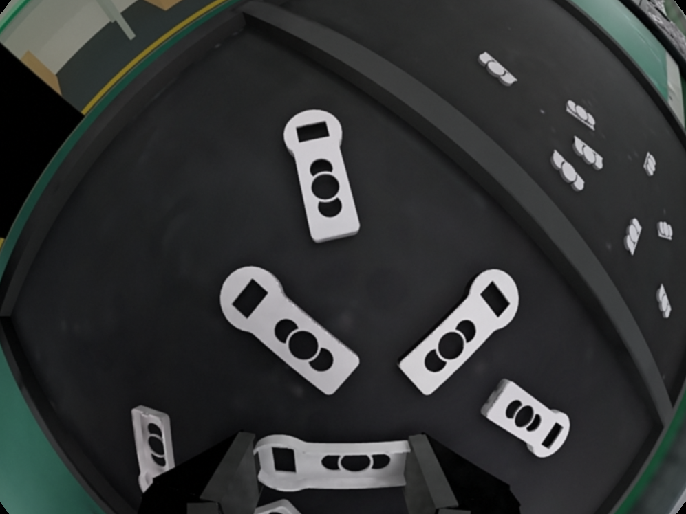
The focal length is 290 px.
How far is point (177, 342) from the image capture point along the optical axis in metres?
0.10

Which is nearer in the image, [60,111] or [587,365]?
[587,365]

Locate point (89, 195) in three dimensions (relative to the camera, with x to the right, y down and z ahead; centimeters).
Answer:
(-14.0, -3.4, 11.4)

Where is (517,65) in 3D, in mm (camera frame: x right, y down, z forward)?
(109, -120, 131)

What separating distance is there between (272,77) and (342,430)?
0.17m

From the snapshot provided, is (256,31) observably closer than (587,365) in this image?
No

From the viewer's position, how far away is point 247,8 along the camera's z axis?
12.1cm

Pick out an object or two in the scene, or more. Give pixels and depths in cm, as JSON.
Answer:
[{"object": "white perforated slab", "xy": [326, 225], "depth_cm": 10.7}, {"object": "small white triple disc", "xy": [634, 222], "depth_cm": 11.5}]

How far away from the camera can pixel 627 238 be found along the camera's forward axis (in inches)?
4.45

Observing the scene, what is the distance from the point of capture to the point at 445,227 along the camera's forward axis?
11.4 centimetres

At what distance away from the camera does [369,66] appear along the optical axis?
11.3cm

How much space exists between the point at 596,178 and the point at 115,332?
0.888 feet

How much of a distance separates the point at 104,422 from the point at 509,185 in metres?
0.23

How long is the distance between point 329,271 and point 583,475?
0.20m

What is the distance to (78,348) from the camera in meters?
0.10

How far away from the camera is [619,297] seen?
0.327 feet

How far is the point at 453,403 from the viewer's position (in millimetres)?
103

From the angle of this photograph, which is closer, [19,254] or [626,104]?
[19,254]
